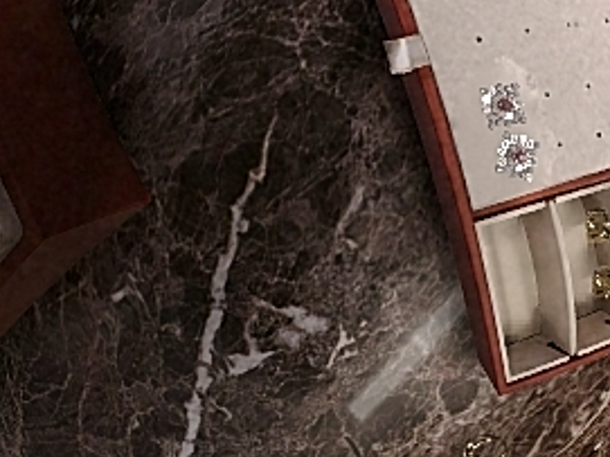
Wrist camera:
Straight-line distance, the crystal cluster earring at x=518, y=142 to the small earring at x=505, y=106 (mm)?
around 10 millimetres
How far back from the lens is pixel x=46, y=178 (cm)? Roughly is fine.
around 9 centimetres
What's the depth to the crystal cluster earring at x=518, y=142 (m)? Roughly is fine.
around 0.09 metres
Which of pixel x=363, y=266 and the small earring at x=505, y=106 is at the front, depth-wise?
the small earring at x=505, y=106
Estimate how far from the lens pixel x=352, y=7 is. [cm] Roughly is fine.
around 12 centimetres
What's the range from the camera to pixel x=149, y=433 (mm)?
around 158 millimetres
